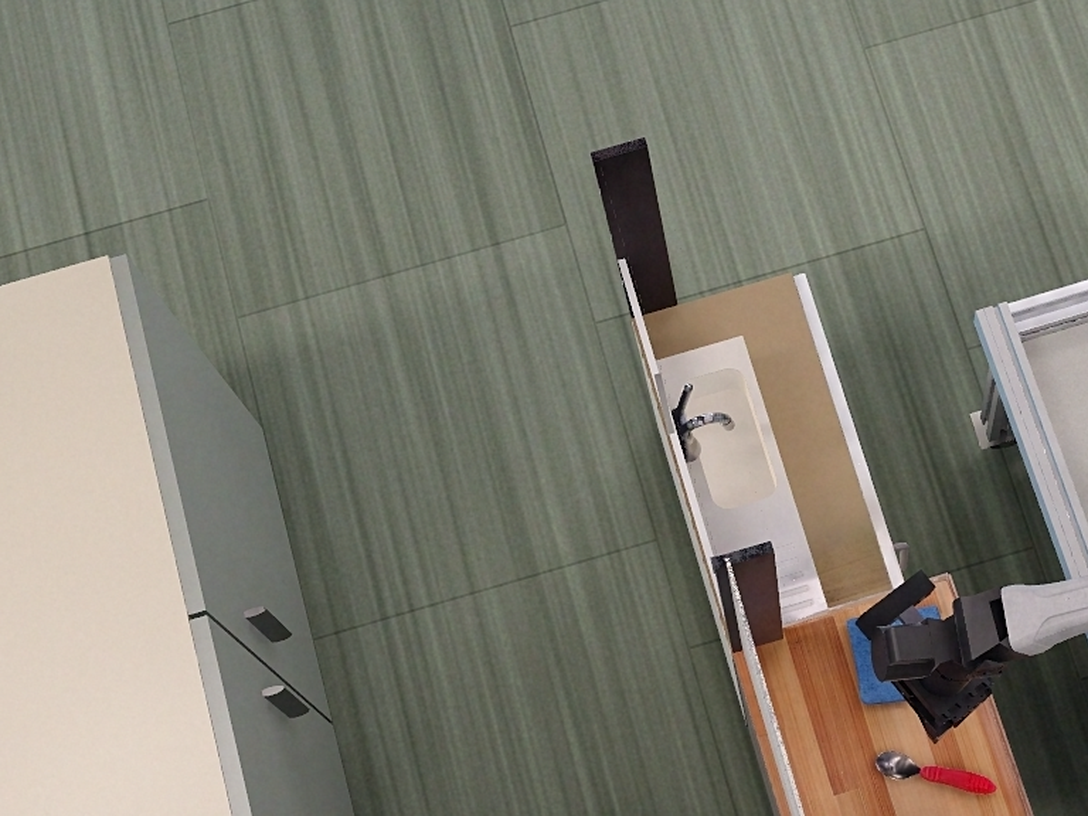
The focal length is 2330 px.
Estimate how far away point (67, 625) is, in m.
2.54
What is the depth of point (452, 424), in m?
3.34
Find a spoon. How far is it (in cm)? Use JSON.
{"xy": [893, 760], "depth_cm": 263.0}
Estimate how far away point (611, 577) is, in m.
3.25
